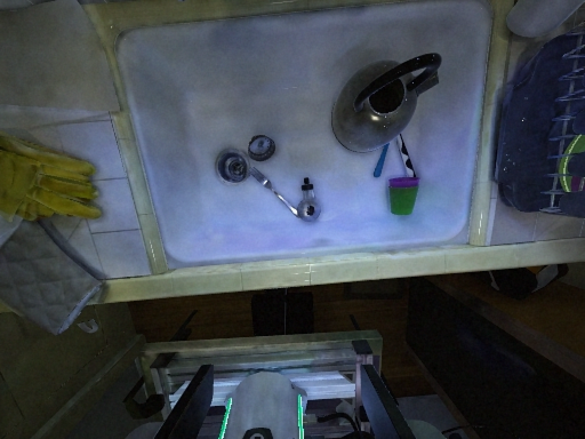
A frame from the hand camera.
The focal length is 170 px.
Q1. What depth would a depth sensor at the camera report for the green cup at (401, 204)?
A1. 48.1 cm

Q2. Which has more distance from the camera: the yellow gloves at (30, 188) or pixel (373, 400)?
A2. The yellow gloves at (30, 188)

Q3. In three-dimensional space, how far apart are the steel kettle at (387, 105) and the green cup at (401, 204)?
A3. 27.6 cm

